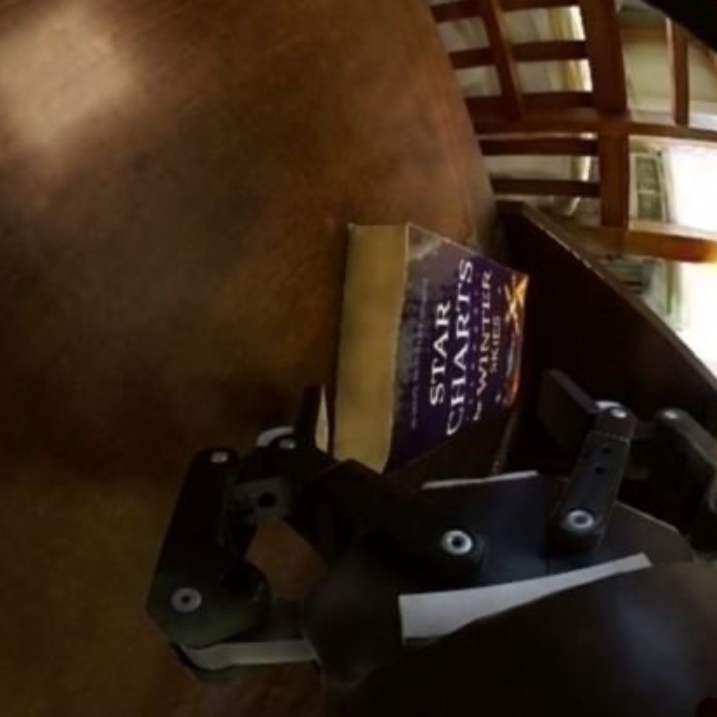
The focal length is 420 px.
Input: Along the camera's depth axis, how much farther is pixel 266,256 than pixel 108,394? Answer in cm. Reply in plain English.
Output: Close to 3.9 centimeters.
Input: What's the distance from my viewpoint to pixel 240,714? Answer in cm. Reply in plain English.
Output: I'd estimate 15.4 centimeters.
Input: Give the depth of the dark blue book @ 398,330 relative to the camera. Answer in cm. Reply in plain English.
Output: Looks like 16.1 centimeters.
Input: Tell me which of pixel 660,342 and pixel 273,73 is more distant from the lens. Reply in plain English.
Output: Pixel 660,342 is the more distant one.
Input: Can you tell how far pixel 372,105 is from the camera? Answer in cm. Reply in plain English.
Output: 17.2 centimeters.
Input: Tell me how far into the scene pixel 313,400 sits, measured from the camera. Answer in cm. Reply in plain English.
Output: Close to 14.3 centimeters.
